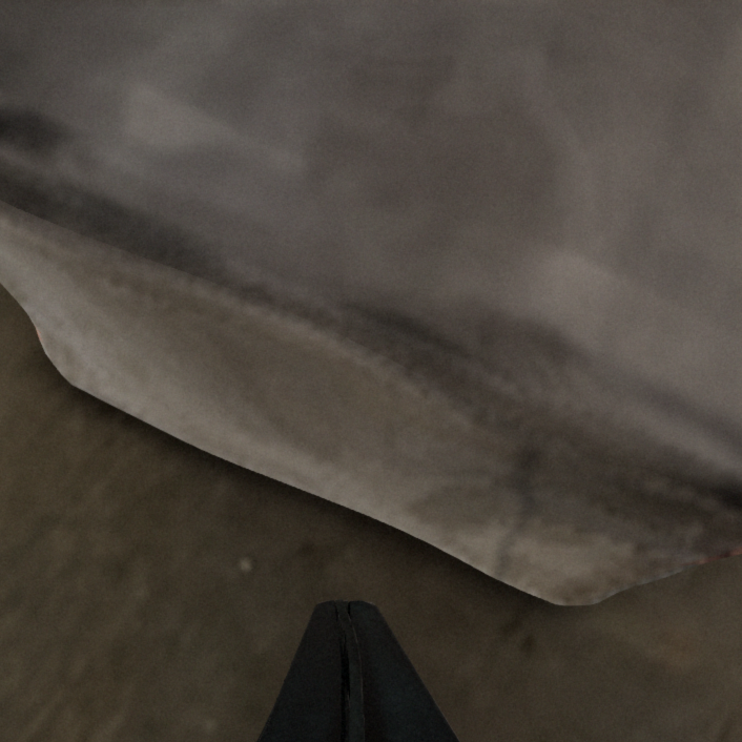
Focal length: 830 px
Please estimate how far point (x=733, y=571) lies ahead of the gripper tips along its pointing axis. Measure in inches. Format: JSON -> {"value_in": 1.7}
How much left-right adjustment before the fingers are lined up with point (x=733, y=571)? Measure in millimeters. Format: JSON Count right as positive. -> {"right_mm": 74}
